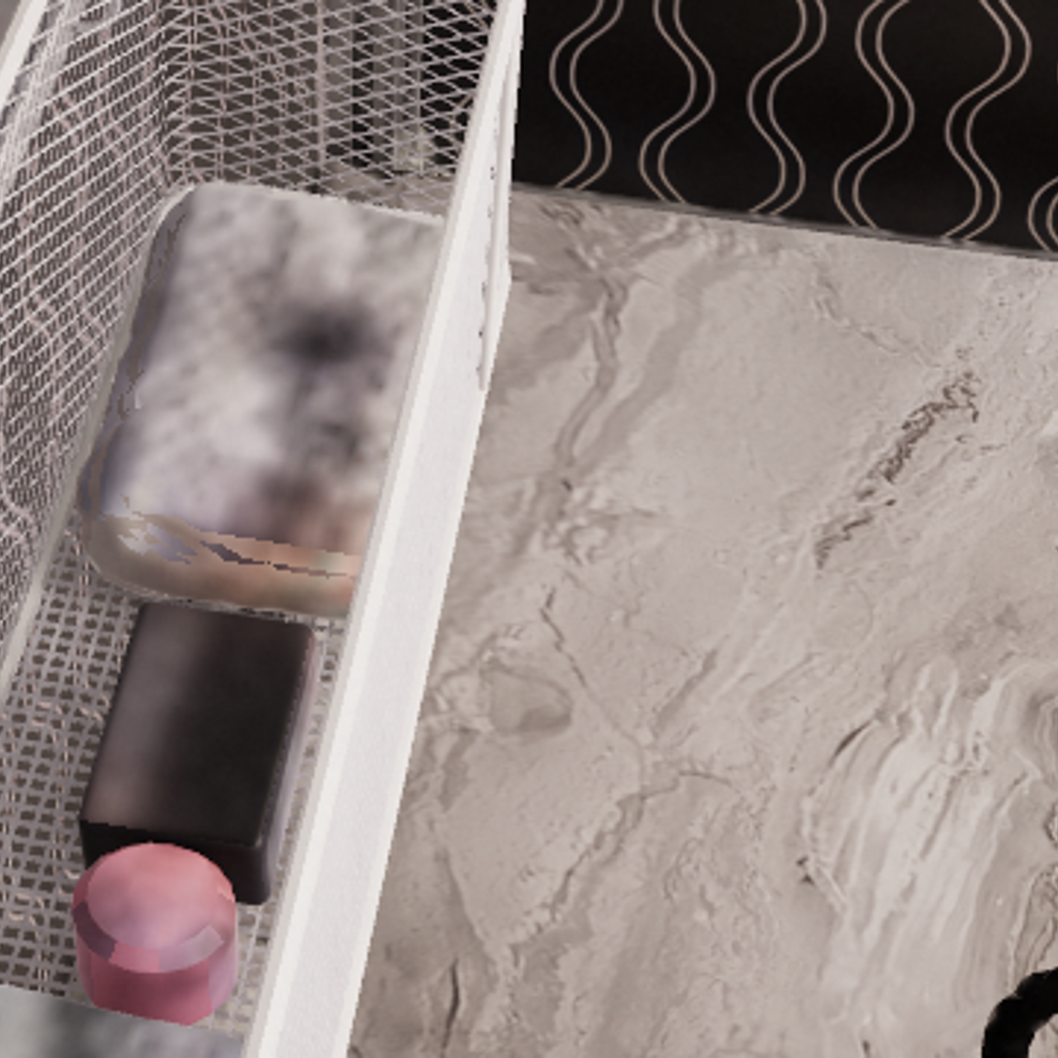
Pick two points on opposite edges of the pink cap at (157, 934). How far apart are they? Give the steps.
Physical span ≈ 2.9 cm
Opposite edges: (74, 934), (238, 934)
Span in the image = 238 - 74 = 164 px
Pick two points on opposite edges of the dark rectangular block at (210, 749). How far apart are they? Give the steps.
Physical span ≈ 3.8 cm
Opposite edges: (103, 725), (299, 770)
Span in the image = √((299 - 103)² + (770 - 725)²) = 201 px
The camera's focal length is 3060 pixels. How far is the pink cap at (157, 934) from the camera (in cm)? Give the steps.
Depth = focal length · physical span / span in the image = 3060 · 2.9 / 164 = 54.1 cm
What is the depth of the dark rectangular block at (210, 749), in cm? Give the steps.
Depth = focal length · physical span / span in the image = 3060 · 3.8 / 201 = 57.9 cm
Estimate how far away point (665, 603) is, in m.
1.068
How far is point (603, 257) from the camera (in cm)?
119.9
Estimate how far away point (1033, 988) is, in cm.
65.1
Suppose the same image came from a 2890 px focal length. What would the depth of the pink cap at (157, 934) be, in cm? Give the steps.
Depth = focal length · physical span / span in the image = 2890 · 2.9 / 164 = 51.1 cm
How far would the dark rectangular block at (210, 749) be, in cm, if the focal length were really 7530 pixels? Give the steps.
Depth = focal length · physical span / span in the image = 7530 · 3.8 / 201 = 142.4 cm
